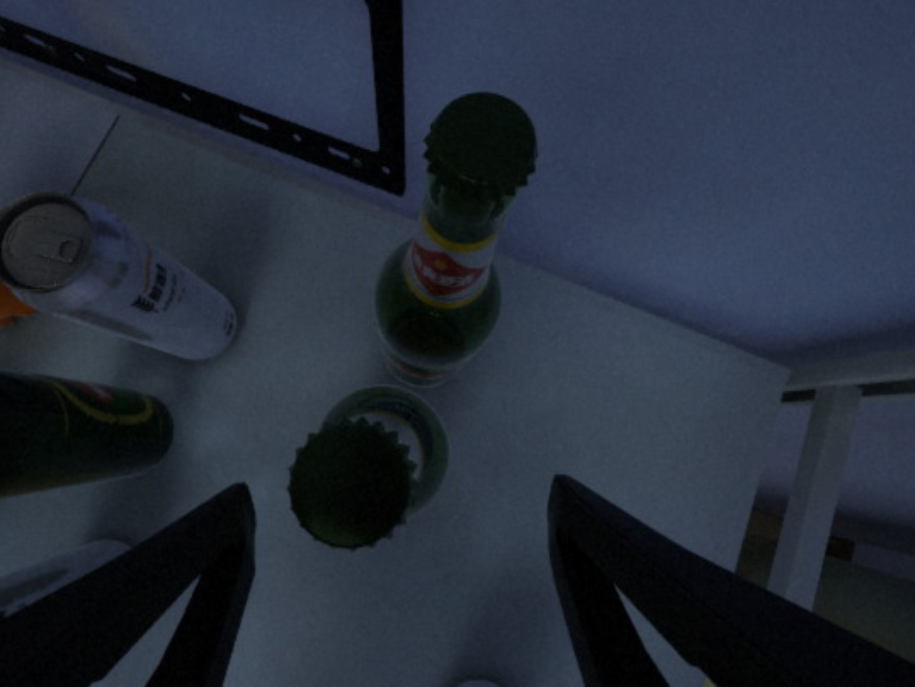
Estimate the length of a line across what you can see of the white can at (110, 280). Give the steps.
Actual size ~ 6.3 cm
Edges: (95, 327), (129, 226)
Apparent size = sqrt((129 - 95)**2 + (327 - 226)**2) = 107 px
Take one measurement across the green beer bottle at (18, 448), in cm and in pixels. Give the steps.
Actual size ~ 7.2 cm
Edges: (18, 371), (18, 496)
Apparent size = 496 - 371 = 125 px
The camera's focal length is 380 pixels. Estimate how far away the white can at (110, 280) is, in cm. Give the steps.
Distance from the camera = focal length * actual size / apparent size = 380 * 6.3 / 107 = 22.4 cm
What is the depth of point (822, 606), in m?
0.74
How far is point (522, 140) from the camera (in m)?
0.10
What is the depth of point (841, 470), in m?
0.31
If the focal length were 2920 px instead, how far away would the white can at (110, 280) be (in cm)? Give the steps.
Distance from the camera = focal length * actual size / apparent size = 2920 * 6.3 / 107 = 171.9 cm
